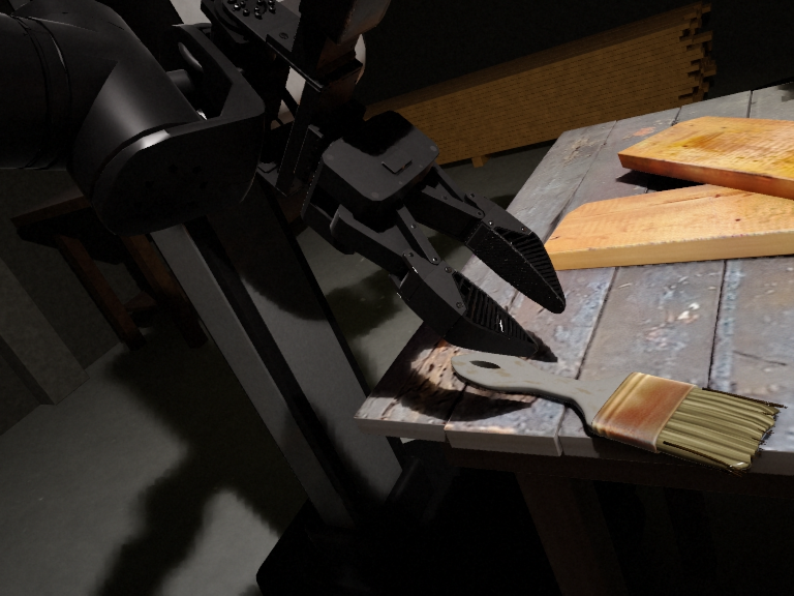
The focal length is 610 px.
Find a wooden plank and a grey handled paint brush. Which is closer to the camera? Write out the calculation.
Wooden plank: pixel (764, 158), depth: about 50.1 cm
Grey handled paint brush: pixel (729, 434), depth: about 31.3 cm
Compare the depths: 31.3 < 50.1
Answer: grey handled paint brush
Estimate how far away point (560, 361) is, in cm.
43.6
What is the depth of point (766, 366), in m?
0.358
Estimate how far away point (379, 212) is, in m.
0.366
